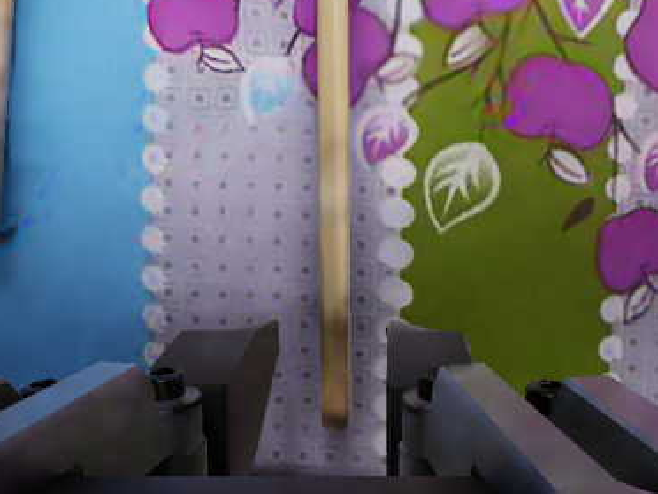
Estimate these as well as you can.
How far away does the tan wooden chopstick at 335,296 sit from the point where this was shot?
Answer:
about 164 mm
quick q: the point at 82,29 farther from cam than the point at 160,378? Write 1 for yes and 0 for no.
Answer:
1
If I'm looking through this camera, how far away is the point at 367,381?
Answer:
about 174 mm
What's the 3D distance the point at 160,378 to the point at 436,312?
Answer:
about 89 mm
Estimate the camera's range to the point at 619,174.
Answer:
about 163 mm
